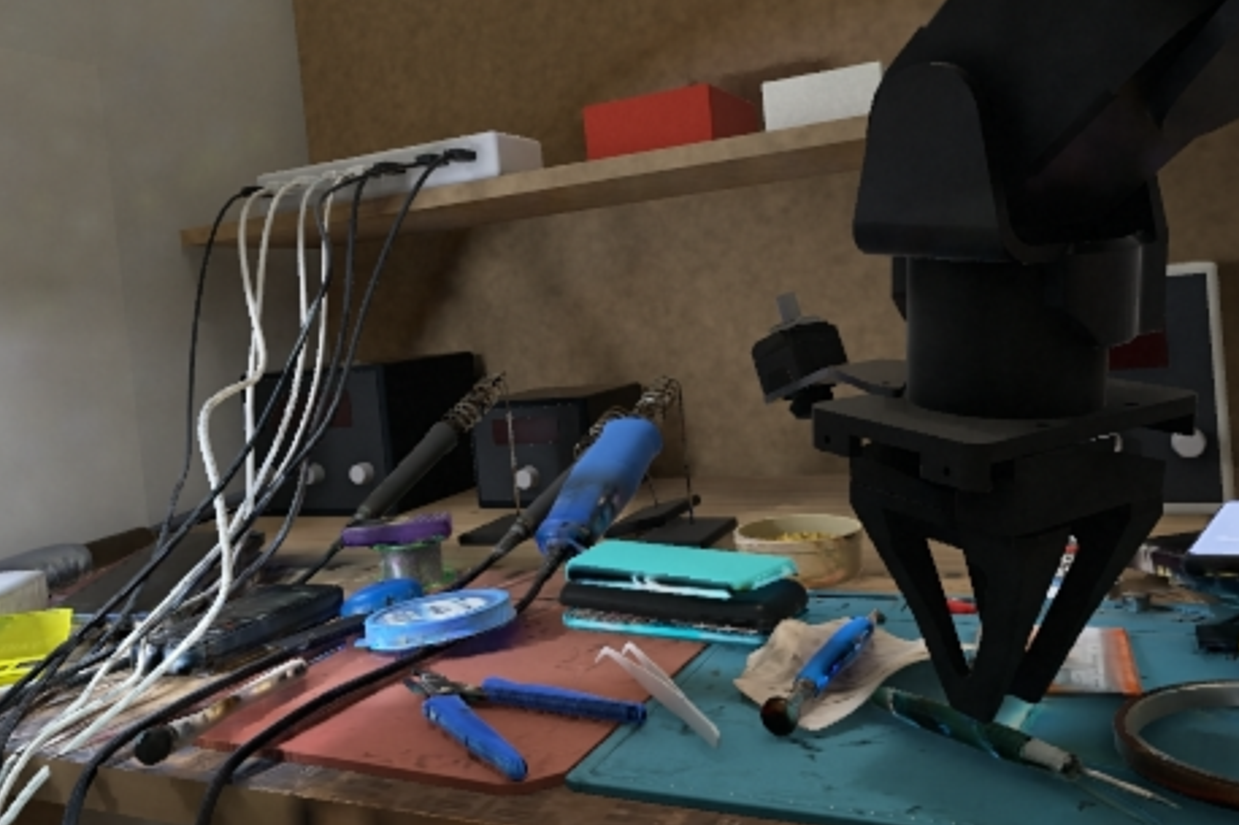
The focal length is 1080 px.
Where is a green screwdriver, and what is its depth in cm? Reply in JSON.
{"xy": [972, 737], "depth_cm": 34.2}
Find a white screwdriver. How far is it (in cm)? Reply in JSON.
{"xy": [160, 747], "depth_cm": 39.6}
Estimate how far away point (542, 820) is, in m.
0.336
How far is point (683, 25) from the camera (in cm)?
93.6
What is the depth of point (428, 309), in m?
1.076
